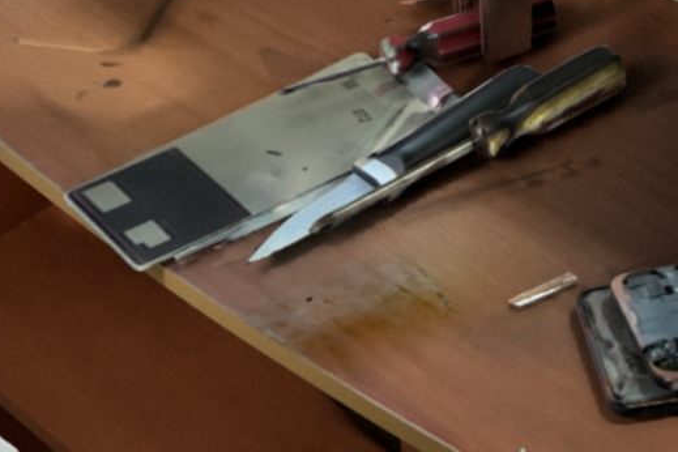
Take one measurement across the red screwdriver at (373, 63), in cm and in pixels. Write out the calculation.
True span ≈ 9.6 cm
Endpoints: (278, 93), (480, 30)
Span in the image = √((480 - 278)² + (93 - 30)²) = 212 px
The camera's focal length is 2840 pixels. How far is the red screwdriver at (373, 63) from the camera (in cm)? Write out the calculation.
Depth = focal length × true span / span in the image = 2840 × 9.6 / 212 = 128.6 cm
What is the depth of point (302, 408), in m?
1.514
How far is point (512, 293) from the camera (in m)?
1.159
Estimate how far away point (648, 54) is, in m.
1.273
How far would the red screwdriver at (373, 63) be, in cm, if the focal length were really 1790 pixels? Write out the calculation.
Depth = focal length × true span / span in the image = 1790 × 9.6 / 212 = 81.1 cm
